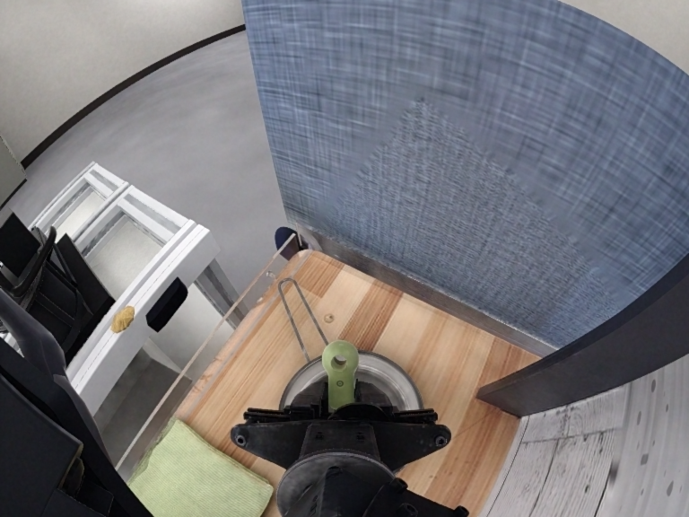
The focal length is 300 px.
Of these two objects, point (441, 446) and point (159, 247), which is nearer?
point (441, 446)

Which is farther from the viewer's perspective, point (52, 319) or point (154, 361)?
point (154, 361)

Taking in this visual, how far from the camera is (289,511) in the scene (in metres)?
0.066

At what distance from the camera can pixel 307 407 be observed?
5.14 inches

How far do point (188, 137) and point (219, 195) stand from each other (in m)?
0.639

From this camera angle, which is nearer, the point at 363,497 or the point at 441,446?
the point at 363,497

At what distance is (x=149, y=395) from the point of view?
1.368ft

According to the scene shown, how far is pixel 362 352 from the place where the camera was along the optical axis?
20.4 cm

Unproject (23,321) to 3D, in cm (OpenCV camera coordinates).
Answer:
(-5.1, 1.0, 2.7)

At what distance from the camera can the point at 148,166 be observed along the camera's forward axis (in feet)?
4.295

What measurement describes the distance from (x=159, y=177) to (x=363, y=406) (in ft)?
4.990

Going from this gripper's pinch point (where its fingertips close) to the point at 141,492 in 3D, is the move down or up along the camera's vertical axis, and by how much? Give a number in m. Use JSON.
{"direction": "down", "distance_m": 0.101}

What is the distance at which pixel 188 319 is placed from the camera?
2.014 ft

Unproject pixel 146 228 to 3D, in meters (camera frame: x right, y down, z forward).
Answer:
(-0.258, -0.039, 0.330)

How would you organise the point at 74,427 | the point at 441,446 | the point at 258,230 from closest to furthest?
the point at 74,427
the point at 441,446
the point at 258,230

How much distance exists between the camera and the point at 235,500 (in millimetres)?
159

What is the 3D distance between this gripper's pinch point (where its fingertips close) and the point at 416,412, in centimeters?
5.7

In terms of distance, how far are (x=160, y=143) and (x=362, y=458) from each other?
1901mm

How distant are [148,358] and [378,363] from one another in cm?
40.9

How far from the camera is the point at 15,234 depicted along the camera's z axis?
0.150 m

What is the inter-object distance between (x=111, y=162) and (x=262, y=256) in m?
1.383

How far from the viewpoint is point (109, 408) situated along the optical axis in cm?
34.5

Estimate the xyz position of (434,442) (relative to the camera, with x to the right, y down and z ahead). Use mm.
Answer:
(41, 84, 114)

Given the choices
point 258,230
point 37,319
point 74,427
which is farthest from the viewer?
point 258,230

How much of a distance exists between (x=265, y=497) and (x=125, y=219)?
43.2cm

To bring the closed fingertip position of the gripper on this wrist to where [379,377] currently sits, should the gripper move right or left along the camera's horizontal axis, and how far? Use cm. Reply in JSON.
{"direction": "right", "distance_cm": 2.9}

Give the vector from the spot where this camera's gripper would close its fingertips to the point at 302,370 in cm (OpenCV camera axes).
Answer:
(-2.7, -1.2, 1.8)
